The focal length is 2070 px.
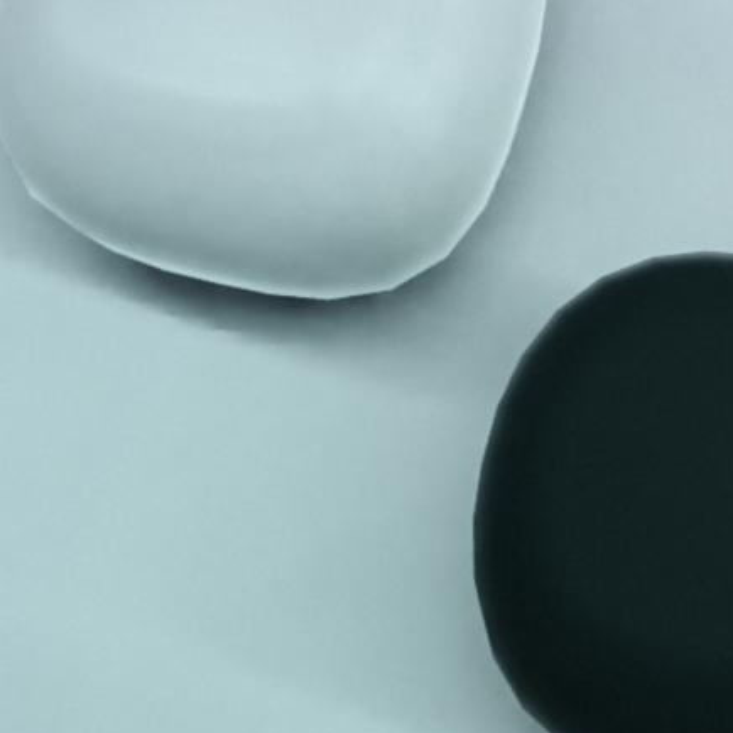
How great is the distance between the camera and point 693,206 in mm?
503

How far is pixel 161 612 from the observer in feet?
1.639

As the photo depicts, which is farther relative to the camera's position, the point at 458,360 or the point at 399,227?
the point at 458,360

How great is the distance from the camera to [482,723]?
47.8cm

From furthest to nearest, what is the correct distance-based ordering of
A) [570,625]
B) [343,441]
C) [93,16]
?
1. [343,441]
2. [93,16]
3. [570,625]

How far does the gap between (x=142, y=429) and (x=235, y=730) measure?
7.9 centimetres

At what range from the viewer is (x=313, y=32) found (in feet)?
1.466

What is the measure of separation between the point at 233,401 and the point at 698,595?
158 millimetres

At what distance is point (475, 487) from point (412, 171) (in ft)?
0.280

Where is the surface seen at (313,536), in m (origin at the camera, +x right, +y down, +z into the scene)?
(-0.013, 0.041, 0.498)

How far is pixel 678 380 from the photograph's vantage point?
0.404 meters

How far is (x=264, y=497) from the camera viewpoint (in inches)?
19.80

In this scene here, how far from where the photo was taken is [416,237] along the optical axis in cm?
46.5

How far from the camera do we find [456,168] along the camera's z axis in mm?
459

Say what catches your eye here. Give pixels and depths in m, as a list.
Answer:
- dark rounded container (662,546): 0.395 m

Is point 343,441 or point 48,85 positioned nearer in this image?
point 48,85

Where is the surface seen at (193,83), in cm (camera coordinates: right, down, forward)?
(-3.8, -6.1, 44.9)

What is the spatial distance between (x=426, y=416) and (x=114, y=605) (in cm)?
8.9
